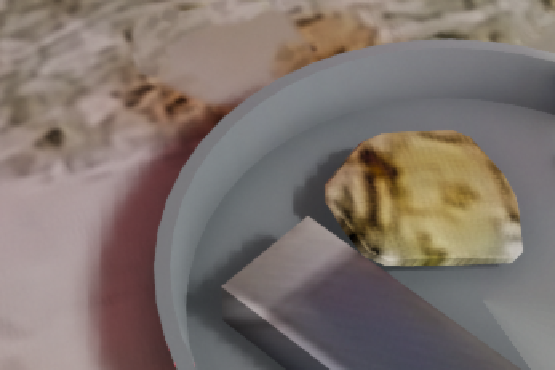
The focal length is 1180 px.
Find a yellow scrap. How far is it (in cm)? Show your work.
Location: (394, 225)
Edge pixels: (326, 203), (514, 194)
Apparent span = √((514 − 326)² + (203 − 194)²) = 188 px
Real span ≈ 5.5 cm
Depth = focal length × real span ÷ apparent span = 1180 × 5.5 ÷ 188 = 34.5 cm
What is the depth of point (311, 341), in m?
0.298
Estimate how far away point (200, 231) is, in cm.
33.2
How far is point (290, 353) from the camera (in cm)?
30.2
